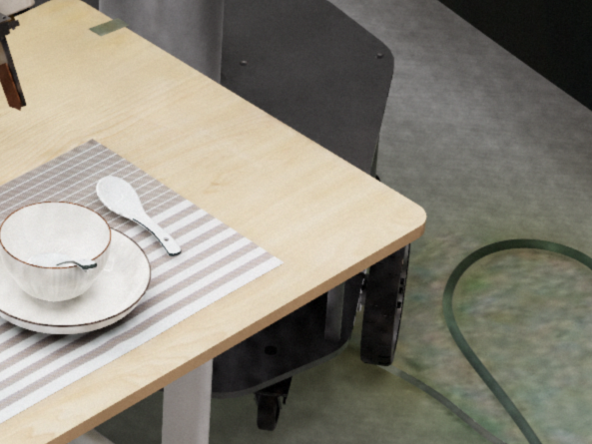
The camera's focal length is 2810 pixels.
Let me know the depth of the white bowl at (54, 231). Report lengths in meters. Leave out the unit. 2.92
The surface at (128, 236) closer than 6 metres to the lens? Reply YES or NO. YES
What's the spatial distance between the white bowl at (54, 231) and the white soup spoon at (120, 192)? Report lengths in meters. Leave out the unit. 0.14
distance the surface at (345, 23) and the surface at (66, 360)
Report lengths in meters. Leave out the unit. 1.11
Which object lies further away from the lens, the white soup spoon at (120, 192) or the surface at (344, 75)? surface at (344, 75)
Between the surface at (128, 236) and the surface at (63, 351), how far is it? Report lengths in meters. Leave out the unit. 0.17
From this vantage point, how far off is the surface at (63, 351)? Report lengths in meters. Leave out the unit. 2.83
